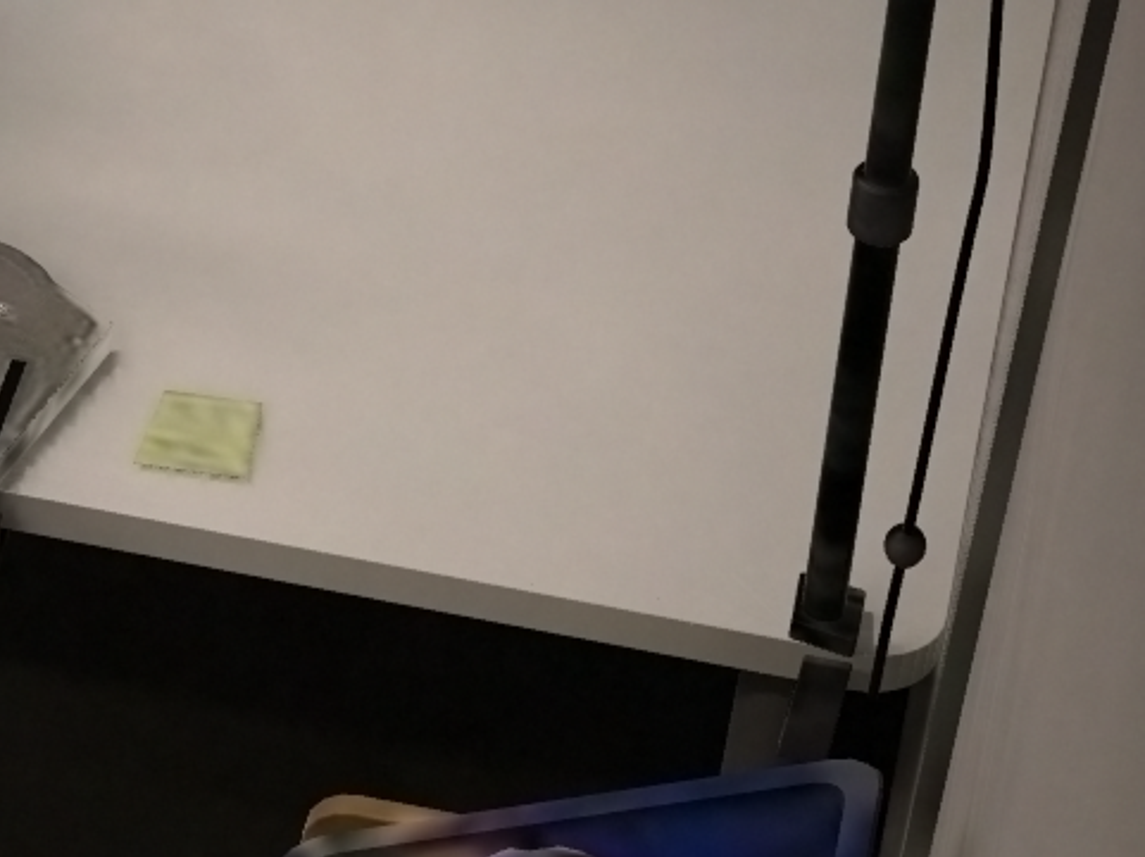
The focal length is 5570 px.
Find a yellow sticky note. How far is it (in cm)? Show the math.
Location: (208, 436)
Endpoints: (150, 426), (254, 441)
Apparent size = sqrt((254 - 150)**2 + (441 - 426)**2) = 105 px
Real size ~ 6.1 cm
Distance = focal length * real size / apparent size = 5570 * 6.1 / 105 = 323.6 cm
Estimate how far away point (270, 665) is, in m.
4.101
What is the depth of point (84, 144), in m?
3.461
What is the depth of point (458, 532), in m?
3.208
